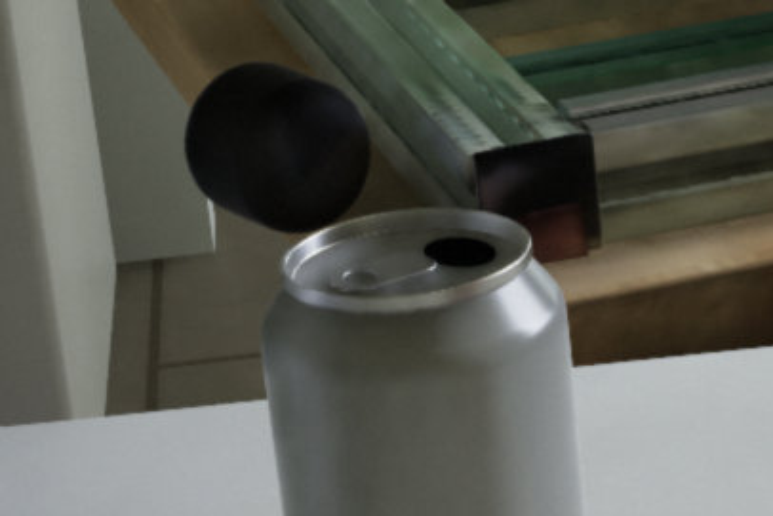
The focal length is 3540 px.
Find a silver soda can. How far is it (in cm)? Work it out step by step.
Position in the image: (393, 404)
Edges: (276, 469), (578, 439)
Apparent span = √((578 - 276)² + (469 - 439)²) = 303 px
True span ≈ 6.5 cm
Depth = focal length × true span / apparent span = 3540 × 6.5 / 303 = 75.9 cm
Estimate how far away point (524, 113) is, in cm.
110.5
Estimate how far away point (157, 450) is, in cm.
97.7
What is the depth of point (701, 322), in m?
1.072
